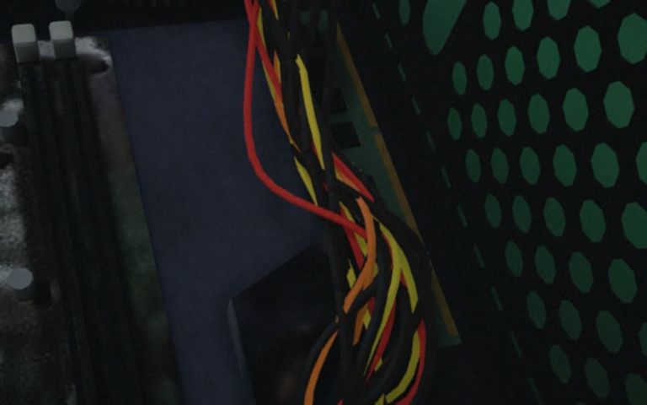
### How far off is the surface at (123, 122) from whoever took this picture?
241 mm

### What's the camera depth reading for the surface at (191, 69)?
259 mm

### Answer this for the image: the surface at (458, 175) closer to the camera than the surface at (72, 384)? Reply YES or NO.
NO

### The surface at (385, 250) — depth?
201 mm

